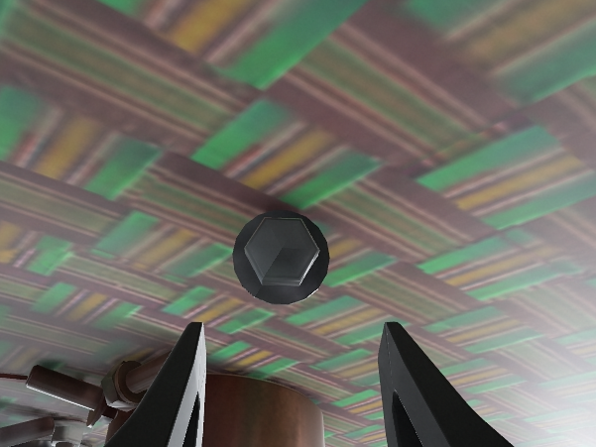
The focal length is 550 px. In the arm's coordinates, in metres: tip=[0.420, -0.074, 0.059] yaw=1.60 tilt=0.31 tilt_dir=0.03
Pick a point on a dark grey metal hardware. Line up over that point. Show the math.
Dark grey metal hardware: at (275, 261)
Going straight down, the gripper lands at: (291, 290)
Offset right in the image ≈ -0.005 m
Offset up in the image ≈ 0.008 m
Image right, in the arm's axes = (cos(yaw), sin(yaw)) = (cos(1.60), sin(1.60)) = (-0.029, 1.000)
Image up, in the arm's axes = (-sin(yaw), cos(yaw)) = (-1.000, -0.029)
Move = offset right × image right + offset up × image up = -0.005 × (-0.029, 1.000) + 0.008 × (-1.000, -0.029) = (-0.008, -0.005) m
Target = tip + move = (0.420, -0.074) + (-0.008, -0.005) = (0.412, -0.079) m
Length of the move = √((-0.008)² + (-0.005)²) = 0.009 m
Lined up to begin with (within 0.02 m)? 0.009 < 0.02, so yes
